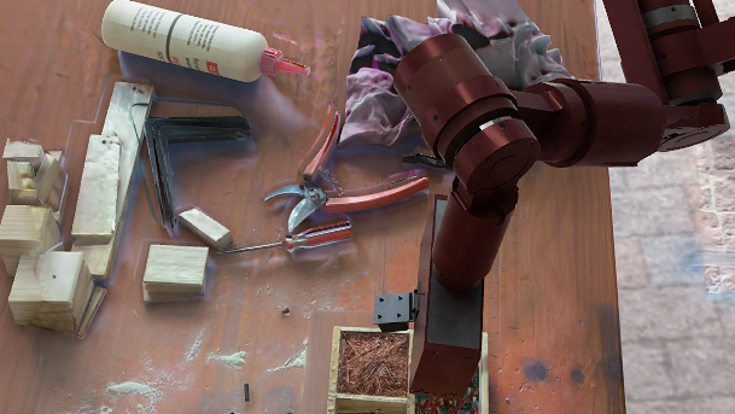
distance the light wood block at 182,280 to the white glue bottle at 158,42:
301 mm
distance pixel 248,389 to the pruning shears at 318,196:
225 mm
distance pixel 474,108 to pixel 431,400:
388 mm
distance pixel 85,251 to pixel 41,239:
45 mm
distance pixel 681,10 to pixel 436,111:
317 mm
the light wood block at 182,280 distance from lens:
1135 mm
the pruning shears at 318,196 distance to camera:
1191 mm
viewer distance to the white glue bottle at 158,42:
1281 mm
